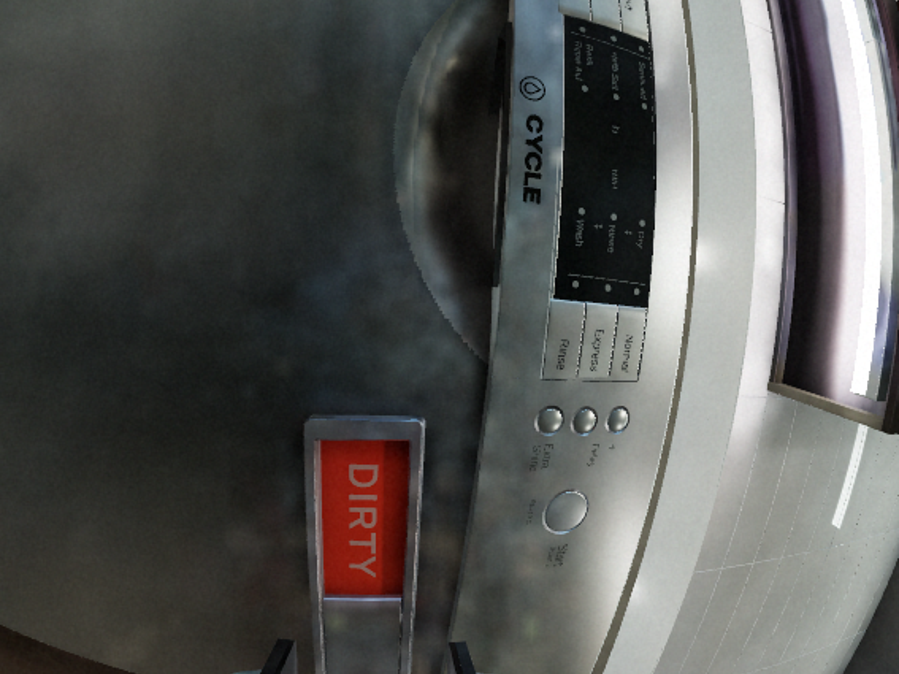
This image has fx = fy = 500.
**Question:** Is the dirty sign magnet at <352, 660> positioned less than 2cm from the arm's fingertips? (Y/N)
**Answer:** N

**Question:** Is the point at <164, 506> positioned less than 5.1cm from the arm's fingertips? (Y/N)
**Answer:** N

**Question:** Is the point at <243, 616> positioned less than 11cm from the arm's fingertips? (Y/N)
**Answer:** Y

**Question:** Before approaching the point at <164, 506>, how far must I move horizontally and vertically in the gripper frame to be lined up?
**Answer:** left 9.9cm / up 5.5cm

